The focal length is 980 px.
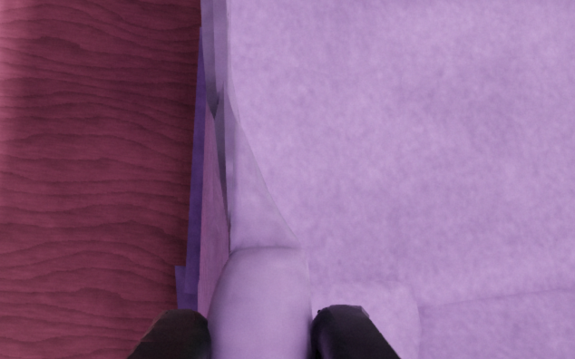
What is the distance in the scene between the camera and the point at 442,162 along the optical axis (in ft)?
1.119

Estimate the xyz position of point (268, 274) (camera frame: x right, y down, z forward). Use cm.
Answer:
(-0.2, 1.1, 11.6)

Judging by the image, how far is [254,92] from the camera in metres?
0.312

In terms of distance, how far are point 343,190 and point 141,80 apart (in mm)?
75

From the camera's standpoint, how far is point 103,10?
31.9 centimetres

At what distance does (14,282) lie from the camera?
0.287 meters

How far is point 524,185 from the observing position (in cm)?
34.9

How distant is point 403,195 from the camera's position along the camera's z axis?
13.10 inches

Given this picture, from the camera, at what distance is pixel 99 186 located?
0.303m

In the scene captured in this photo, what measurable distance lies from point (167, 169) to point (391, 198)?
0.250 feet

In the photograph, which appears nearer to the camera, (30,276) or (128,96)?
(30,276)

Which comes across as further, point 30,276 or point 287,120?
point 287,120

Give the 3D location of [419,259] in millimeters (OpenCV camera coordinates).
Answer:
(44, 27, 328)

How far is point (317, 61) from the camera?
327mm

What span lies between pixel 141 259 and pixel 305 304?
0.191 m

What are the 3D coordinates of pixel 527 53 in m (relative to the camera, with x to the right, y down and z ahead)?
(0.088, -0.046, 0.365)

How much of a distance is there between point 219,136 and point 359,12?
0.695 feet

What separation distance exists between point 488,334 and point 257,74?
0.112m

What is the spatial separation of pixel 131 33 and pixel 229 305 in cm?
22.2

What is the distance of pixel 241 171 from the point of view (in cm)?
13.9
